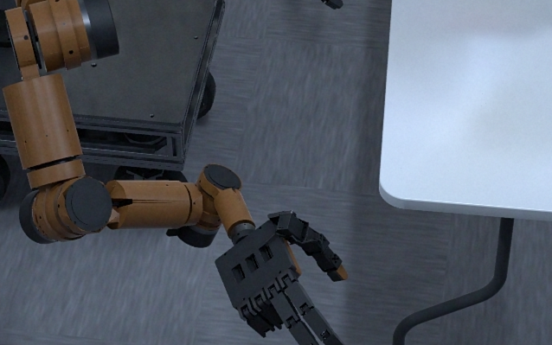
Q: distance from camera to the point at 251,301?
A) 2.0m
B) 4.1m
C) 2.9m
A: C)
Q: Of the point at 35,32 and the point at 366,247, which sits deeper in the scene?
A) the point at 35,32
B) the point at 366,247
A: B)
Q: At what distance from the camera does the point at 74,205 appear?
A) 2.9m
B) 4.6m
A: A)
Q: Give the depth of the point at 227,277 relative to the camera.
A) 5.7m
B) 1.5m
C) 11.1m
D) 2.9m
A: D)
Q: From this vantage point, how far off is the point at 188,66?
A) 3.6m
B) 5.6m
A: A)
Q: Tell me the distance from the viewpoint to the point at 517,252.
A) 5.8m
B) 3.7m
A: B)
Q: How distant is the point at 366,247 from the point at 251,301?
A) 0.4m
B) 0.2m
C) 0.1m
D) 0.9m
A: D)
